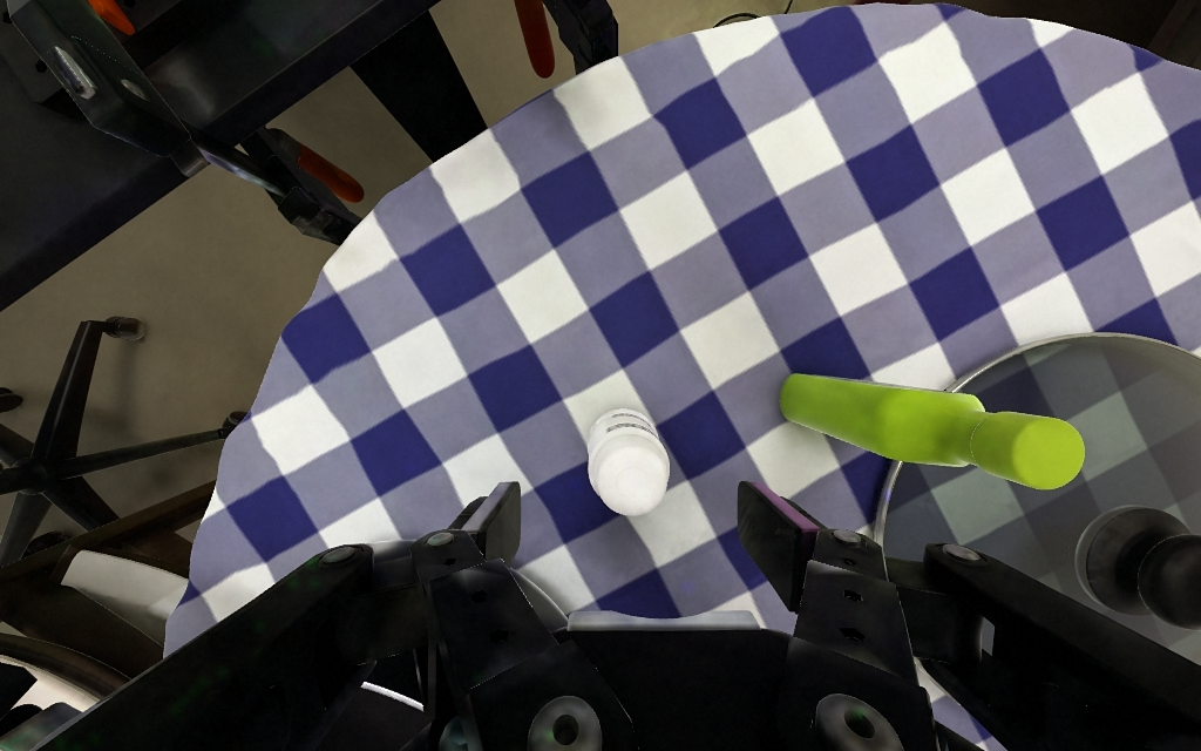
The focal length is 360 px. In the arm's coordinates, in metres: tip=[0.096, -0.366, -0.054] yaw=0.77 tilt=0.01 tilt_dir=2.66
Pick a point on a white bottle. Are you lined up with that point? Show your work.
White bottle: pixel (632, 459)
Where the gripper would land: (623, 479)
Error right in the picture ~ 0.004 m
Error up in the picture ~ 0.009 m
Picture right, in the arm's axes = (cos(yaw), sin(yaw)) = (cos(0.77), sin(0.77)) = (0.718, 0.696)
Picture up, in the arm's axes = (-sin(yaw), cos(yaw)) = (-0.696, 0.718)
Move = error right * picture right + error up * picture up = 0.004 * (0.718, 0.696) + 0.009 * (-0.696, 0.718) = (-0.003, 0.009) m
Target = tip + move = (0.096, -0.366) + (-0.003, 0.009) = (0.093, -0.357) m
Distance to move = sqrt((-0.003)**2 + 0.009**2) = 0.009 m
Lined up (within 0.02 m)? 0.009 < 0.02, so yes
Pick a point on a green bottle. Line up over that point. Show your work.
Green bottle: pixel (812, 405)
Where the gripper would land: (623, 479)
Error right in the picture ~ 0.100 m
Error up in the picture ~ 0.027 m
Picture right, in the arm's axes = (cos(yaw), sin(yaw)) = (cos(0.77), sin(0.77)) = (0.718, 0.696)
Picture up, in the arm's axes = (-sin(yaw), cos(yaw)) = (-0.696, 0.718)
Move = error right * picture right + error up * picture up = 0.100 * (0.718, 0.696) + 0.027 * (-0.696, 0.718) = (0.053, 0.089) m
Target = tip + move = (0.096, -0.366) + (0.053, 0.089) = (0.149, -0.277) m
Distance to move = sqrt(0.053**2 + 0.089**2) = 0.104 m
Lined up already (within 0.02 m)? 0.104 >= 0.02, so no
